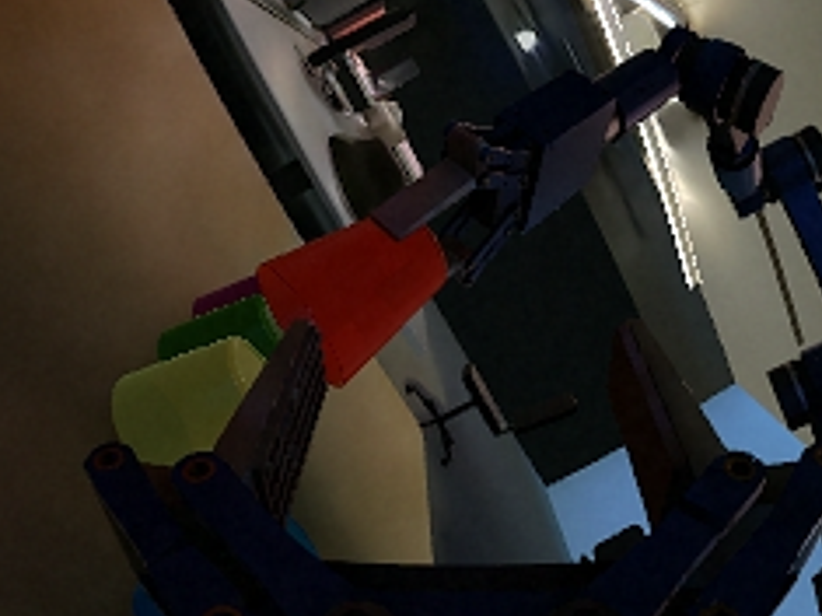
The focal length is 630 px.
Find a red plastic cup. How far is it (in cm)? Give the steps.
Position in the image: (362, 267)
Opposite edges: (320, 238), (399, 328)
Size in the image = sqrt((399 - 320)^2 + (328 - 238)^2) = 120 px
Actual size ≈ 6.2 cm
Distance = focal length * actual size / size in the image = 630 * 6.2 / 120 = 32.5 cm
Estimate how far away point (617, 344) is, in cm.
15.0
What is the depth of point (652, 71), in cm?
45.9
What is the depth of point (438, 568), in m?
0.084
